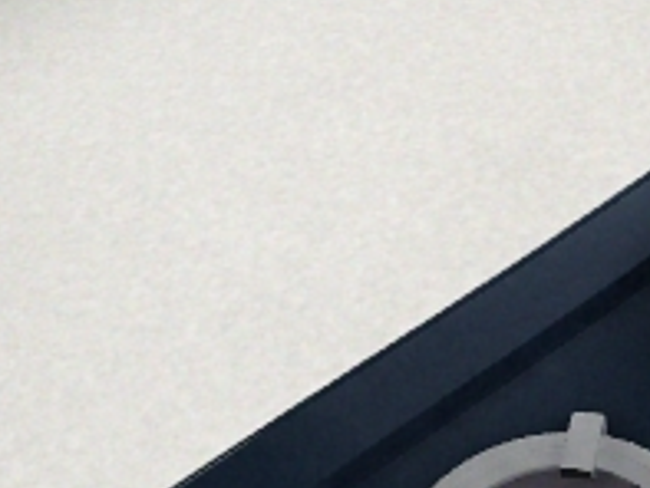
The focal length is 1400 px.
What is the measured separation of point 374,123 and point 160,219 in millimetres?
277

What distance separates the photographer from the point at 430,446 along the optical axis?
36.9 centimetres

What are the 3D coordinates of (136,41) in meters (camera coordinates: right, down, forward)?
(-0.251, -0.272, 1.927)

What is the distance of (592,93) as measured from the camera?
1630 mm

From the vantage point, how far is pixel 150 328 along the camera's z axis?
150.4cm

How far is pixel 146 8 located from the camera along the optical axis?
1.984m

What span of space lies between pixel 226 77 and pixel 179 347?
473 mm

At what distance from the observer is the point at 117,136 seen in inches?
69.84

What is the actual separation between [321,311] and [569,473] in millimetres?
1121

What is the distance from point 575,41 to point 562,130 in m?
0.173

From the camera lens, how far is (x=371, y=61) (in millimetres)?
1776

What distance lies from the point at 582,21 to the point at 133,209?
0.600 m

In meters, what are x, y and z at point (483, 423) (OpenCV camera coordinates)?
(0.042, 0.048, 0.371)

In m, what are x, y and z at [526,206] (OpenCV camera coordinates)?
(0.219, -0.042, 1.512)

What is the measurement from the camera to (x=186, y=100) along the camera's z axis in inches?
70.84

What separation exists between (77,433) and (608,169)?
0.630 meters

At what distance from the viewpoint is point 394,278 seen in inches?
58.09

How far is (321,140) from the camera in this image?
167.9 cm
